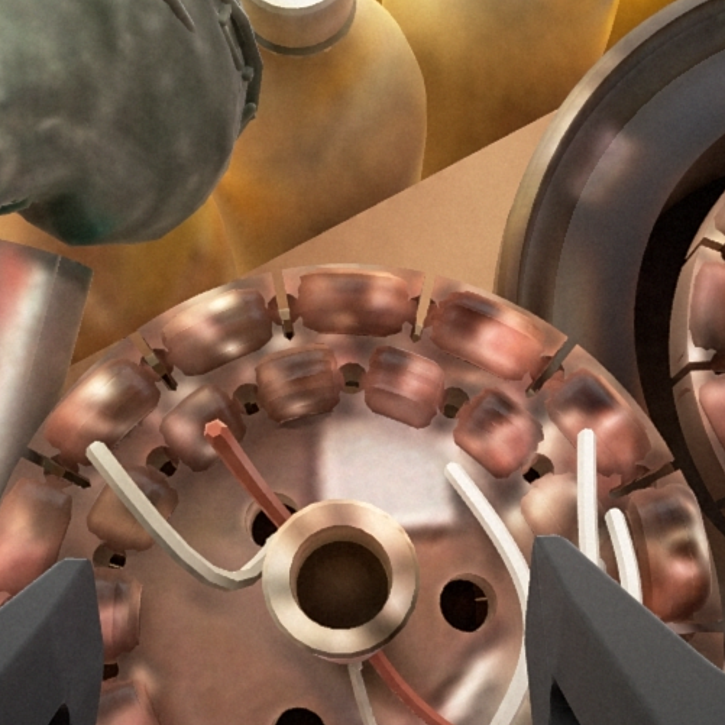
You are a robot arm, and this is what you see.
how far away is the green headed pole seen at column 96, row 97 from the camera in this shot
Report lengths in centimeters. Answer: Roughly 21.1 cm from the viewpoint.
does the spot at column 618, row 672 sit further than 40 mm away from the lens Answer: yes
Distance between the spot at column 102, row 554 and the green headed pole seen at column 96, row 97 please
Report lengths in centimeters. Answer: Approximately 8.2 cm.
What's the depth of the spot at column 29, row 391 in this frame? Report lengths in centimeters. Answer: 21.1 cm.
